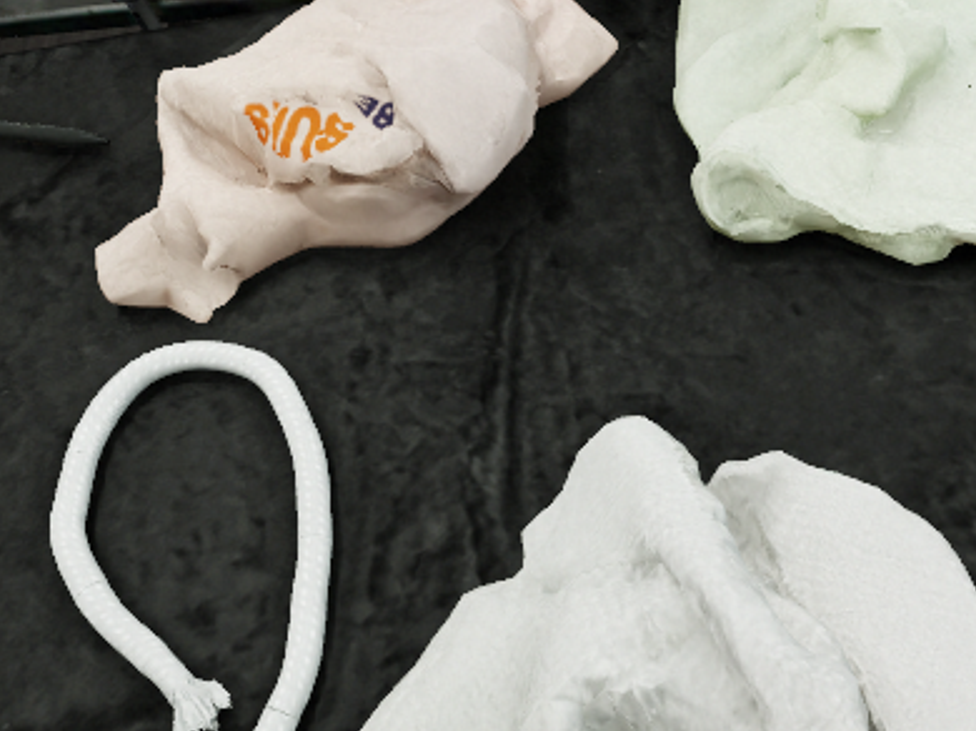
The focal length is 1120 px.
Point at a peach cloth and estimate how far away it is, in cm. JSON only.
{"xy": [314, 128], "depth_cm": 51.0}
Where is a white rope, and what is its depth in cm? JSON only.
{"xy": [314, 521], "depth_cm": 45.2}
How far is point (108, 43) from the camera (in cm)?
66.9
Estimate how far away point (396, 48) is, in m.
0.492
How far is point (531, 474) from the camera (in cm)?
47.2
